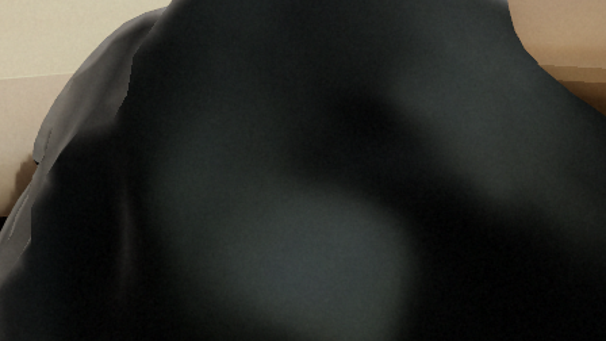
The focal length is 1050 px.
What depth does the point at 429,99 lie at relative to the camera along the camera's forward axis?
134 mm

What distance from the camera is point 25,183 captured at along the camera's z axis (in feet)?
0.81

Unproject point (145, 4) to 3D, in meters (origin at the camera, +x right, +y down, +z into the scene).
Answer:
(-0.040, -0.042, 0.265)

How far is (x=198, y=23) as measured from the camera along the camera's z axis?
0.14 metres

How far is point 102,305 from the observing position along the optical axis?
14.2cm

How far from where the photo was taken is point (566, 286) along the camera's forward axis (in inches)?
5.41

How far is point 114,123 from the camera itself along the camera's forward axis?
0.471 ft

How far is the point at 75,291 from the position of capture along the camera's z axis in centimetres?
14.6

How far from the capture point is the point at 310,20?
138 mm

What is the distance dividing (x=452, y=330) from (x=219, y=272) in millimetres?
32

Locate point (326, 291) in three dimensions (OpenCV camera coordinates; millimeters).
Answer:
(3, 15, 129)

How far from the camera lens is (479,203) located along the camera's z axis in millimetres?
133

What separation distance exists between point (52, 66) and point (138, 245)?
5.16 inches

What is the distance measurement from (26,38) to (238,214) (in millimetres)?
147

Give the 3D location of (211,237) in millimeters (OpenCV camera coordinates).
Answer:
(-11, 8, 129)
